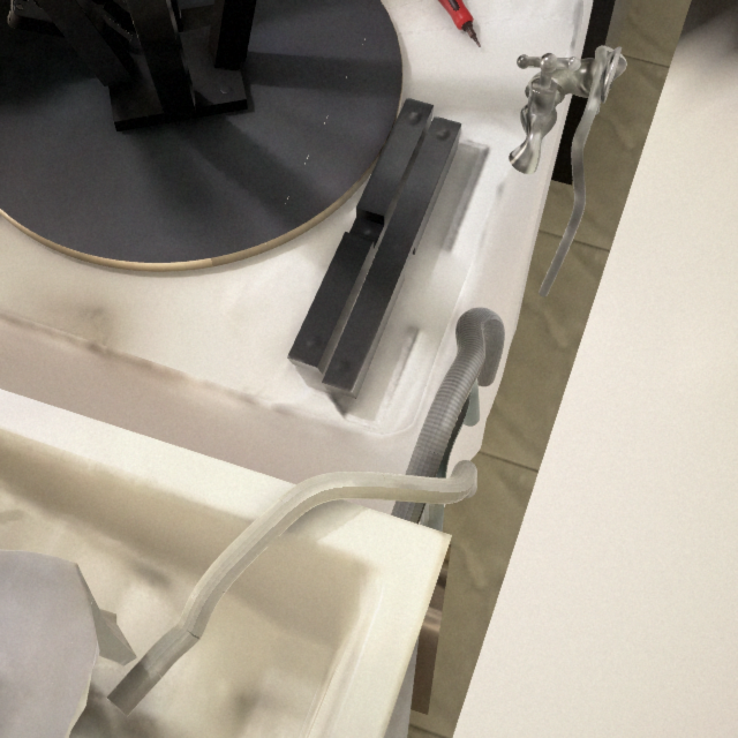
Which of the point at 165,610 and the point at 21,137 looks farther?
the point at 21,137

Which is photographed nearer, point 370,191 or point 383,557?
point 383,557

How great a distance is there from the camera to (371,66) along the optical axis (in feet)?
3.59

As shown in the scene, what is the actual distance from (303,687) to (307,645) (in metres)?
0.04

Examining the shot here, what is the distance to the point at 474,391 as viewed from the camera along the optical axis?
40.98 inches

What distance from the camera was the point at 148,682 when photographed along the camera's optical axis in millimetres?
781

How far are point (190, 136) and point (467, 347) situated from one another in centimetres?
33.6

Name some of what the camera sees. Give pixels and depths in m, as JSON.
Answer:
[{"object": "red screwdriver", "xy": [466, 17], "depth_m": 1.118}, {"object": "plumbing fixture", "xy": [544, 95], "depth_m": 0.970}, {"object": "black cross bar", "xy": [407, 230], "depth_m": 0.992}, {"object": "grey hose", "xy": [441, 418], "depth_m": 0.900}]

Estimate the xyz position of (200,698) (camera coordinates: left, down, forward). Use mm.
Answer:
(131, 254, 887)

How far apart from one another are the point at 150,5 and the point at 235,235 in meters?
0.22

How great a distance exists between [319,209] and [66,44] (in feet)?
1.04

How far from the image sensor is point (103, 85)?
1087 millimetres

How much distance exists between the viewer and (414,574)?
80.1cm

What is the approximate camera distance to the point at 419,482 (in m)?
0.84

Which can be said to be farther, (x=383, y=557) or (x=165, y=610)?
(x=165, y=610)

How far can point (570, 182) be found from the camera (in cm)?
198.7

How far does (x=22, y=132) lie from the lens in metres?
1.06

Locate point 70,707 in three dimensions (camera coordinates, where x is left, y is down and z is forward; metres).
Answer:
(0.159, 0.180, 0.612)
